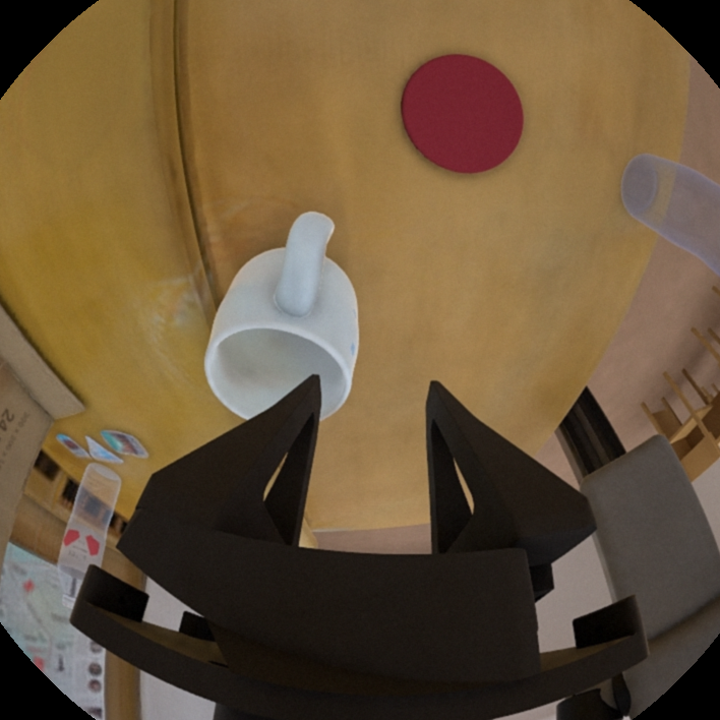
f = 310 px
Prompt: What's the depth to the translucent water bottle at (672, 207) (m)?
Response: About 0.125 metres.

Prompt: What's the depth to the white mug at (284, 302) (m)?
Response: About 0.140 metres.

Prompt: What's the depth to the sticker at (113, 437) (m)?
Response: About 0.281 metres.

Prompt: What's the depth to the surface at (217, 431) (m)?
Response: About 0.279 metres.

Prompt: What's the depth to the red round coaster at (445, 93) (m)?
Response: About 0.141 metres.

